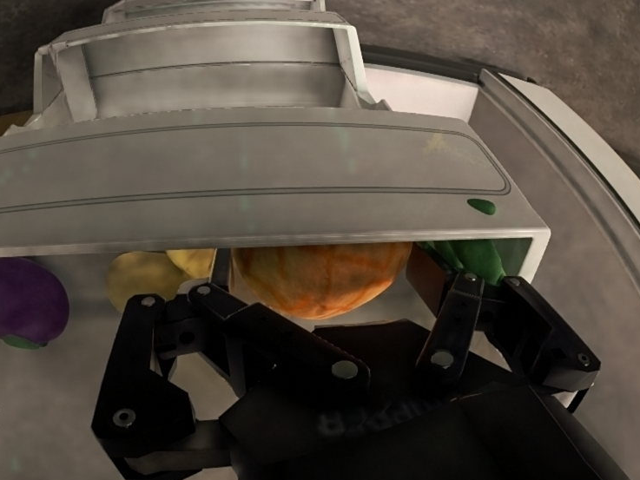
[request] Tell me which of point column 465, row 259 and point column 262, row 408 sits nearer to the lens.
[reply] Point column 262, row 408
[request] Tell me which of point column 82, row 315 and the purple plushy at column 11, row 303 sits nearer to the lens.
[reply] The purple plushy at column 11, row 303
[request] Tell me which of point column 292, row 207 and point column 407, row 141 sits nearer to the lens.
[reply] Point column 292, row 207
[request] Point column 37, row 165 is how far from the camera, in inches? A rough figure will do.
[reply] About 5 inches
[request] what depth is point column 270, row 265 at
Answer in inches. A rough figure will do.
[reply] About 6 inches
[request] how far is it point column 292, row 207 to the purple plushy at column 11, row 303
Answer in inches. A rough figure will do.
[reply] About 8 inches
